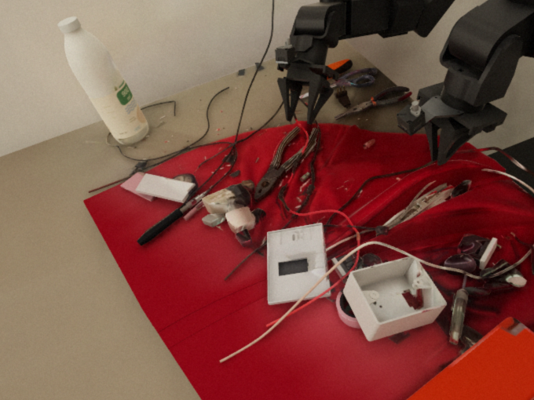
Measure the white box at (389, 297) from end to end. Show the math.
Physical span: about 10.7 cm
Opposite edges: (351, 309), (434, 284)
Span in the image = sqrt((434 - 351)^2 + (309 - 284)^2) = 87 px
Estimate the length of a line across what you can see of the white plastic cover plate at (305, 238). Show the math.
Physical span: about 9.1 cm
Opposite edges: (267, 267), (327, 260)
Span in the image = sqrt((327 - 267)^2 + (267 - 260)^2) = 60 px
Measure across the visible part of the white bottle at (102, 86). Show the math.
Physical span: about 8.6 cm
Opposite edges: (87, 95), (122, 76)
Span in the image = sqrt((122 - 87)^2 + (95 - 76)^2) = 40 px
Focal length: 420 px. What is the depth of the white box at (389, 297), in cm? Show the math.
Depth = focal length * physical span / span in the image = 420 * 10.7 / 87 = 51.7 cm
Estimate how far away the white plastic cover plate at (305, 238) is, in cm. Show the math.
Depth = focal length * physical span / span in the image = 420 * 9.1 / 60 = 63.7 cm
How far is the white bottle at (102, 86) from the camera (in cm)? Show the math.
Depth = focal length * physical span / span in the image = 420 * 8.6 / 40 = 90.3 cm
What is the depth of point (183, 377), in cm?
56.2
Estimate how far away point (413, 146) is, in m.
0.774
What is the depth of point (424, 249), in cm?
61.6
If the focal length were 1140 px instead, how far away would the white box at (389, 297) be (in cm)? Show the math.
Depth = focal length * physical span / span in the image = 1140 * 10.7 / 87 = 140.2 cm
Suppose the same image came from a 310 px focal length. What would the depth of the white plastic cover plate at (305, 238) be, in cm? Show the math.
Depth = focal length * physical span / span in the image = 310 * 9.1 / 60 = 47.0 cm
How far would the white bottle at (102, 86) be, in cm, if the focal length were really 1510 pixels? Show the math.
Depth = focal length * physical span / span in the image = 1510 * 8.6 / 40 = 324.6 cm
